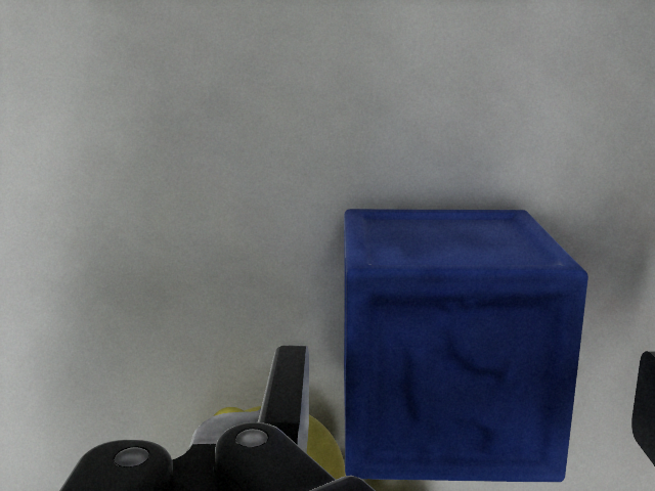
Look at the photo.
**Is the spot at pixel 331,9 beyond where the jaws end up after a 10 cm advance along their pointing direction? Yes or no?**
no

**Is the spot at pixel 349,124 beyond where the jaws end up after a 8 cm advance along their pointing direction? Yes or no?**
no

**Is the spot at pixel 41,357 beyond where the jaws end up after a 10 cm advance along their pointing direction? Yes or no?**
no

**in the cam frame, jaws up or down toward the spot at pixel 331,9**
Move the hand up.

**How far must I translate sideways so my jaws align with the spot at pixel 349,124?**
I'd say 2.7 cm to the left.

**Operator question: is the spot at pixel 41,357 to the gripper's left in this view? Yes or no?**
yes

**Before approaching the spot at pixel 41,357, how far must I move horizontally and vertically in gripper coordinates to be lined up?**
You'd move 12.2 cm to the left and 2.1 cm down.

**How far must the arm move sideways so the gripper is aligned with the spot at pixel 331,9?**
Roughly 3.2 cm to the left.

